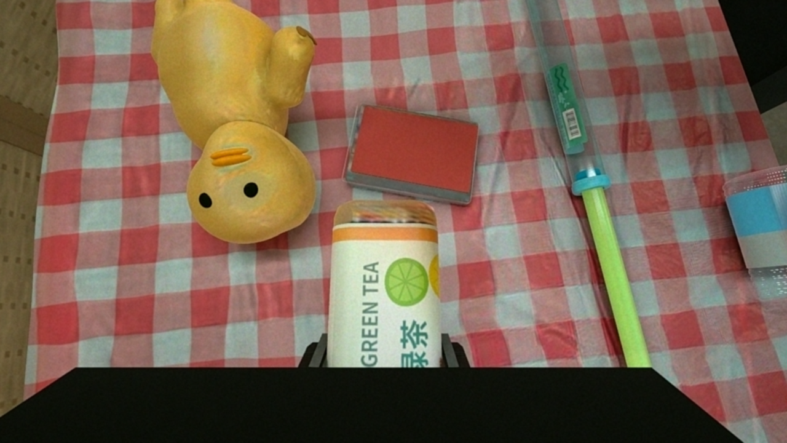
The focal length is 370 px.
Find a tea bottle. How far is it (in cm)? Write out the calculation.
Position in the image: (390, 244)
Edges: (330, 283), (439, 283)
Apparent size = 439 - 330 = 109 px
Real size ≈ 5.7 cm
Depth = focal length * real size / apparent size = 370 * 5.7 / 109 = 19.3 cm
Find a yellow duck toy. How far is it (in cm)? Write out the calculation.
Position in the image: (236, 127)
Edges: (232, 242), (234, 3)
Apparent size = sqrt((234 - 232)^2 + (242 - 3)^2) = 239 px
Real size ≈ 17.5 cm
Depth = focal length * real size / apparent size = 370 * 17.5 / 239 = 27.1 cm
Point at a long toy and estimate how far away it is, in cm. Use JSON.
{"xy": [593, 174], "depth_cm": 32.7}
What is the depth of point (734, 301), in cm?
33.5
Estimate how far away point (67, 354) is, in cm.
32.0
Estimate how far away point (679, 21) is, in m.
0.395
